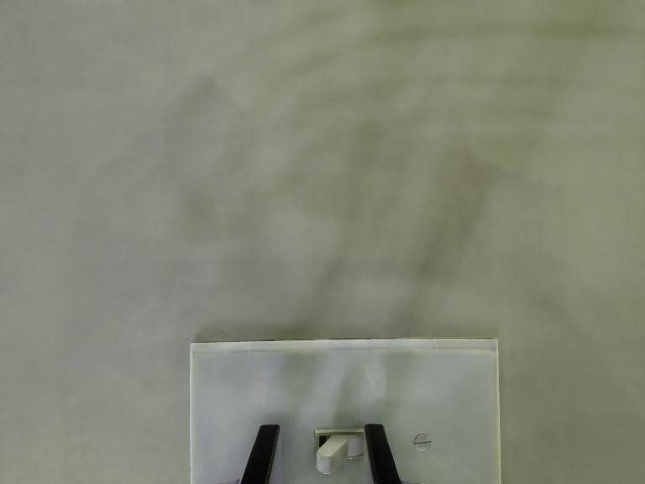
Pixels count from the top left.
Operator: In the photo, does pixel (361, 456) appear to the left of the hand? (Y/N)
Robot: N
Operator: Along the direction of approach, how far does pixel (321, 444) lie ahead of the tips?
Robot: That'd be 0.8 cm.
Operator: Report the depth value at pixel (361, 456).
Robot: About 12.7 cm from the camera.
